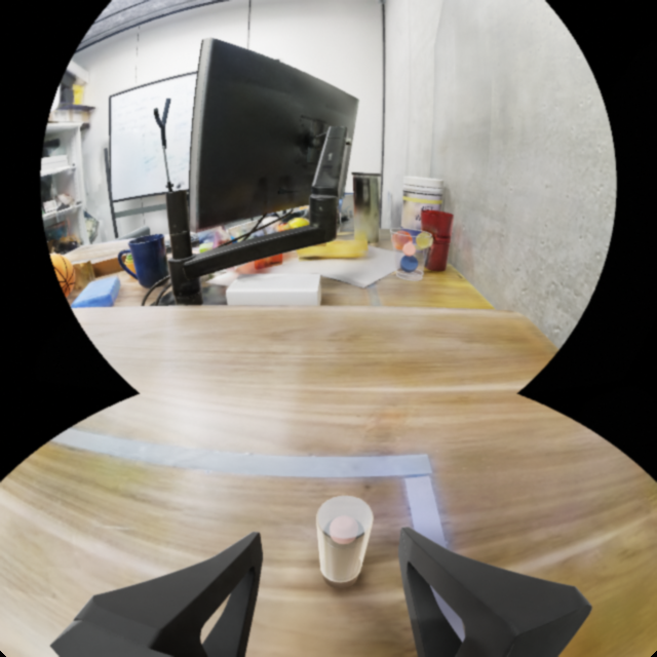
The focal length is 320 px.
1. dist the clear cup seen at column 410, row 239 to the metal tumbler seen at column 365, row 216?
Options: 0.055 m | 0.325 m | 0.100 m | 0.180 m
0.325 m
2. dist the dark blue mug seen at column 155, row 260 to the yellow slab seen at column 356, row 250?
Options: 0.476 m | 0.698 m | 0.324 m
0.476 m
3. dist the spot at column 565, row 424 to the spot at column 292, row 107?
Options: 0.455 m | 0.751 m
0.751 m
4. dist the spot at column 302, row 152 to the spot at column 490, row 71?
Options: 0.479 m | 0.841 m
0.479 m
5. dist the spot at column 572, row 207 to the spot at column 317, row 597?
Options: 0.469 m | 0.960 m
0.469 m
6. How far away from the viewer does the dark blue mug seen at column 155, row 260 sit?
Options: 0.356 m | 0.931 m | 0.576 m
0.576 m
